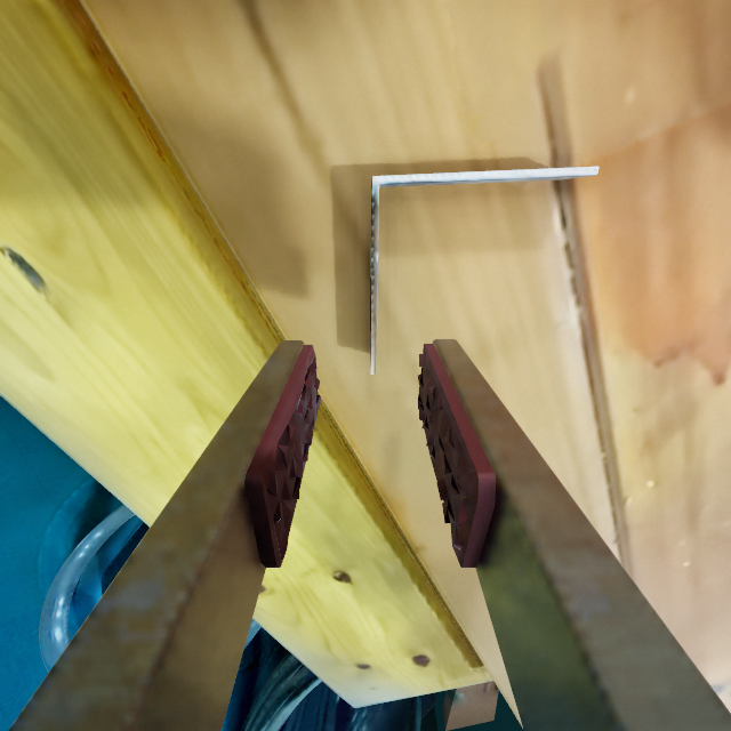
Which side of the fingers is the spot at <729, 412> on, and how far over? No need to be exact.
17cm to the right

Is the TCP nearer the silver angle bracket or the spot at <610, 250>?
The silver angle bracket

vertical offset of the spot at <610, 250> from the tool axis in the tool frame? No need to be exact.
2cm up

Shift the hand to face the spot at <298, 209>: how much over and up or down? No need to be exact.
2cm to the left; 3cm up

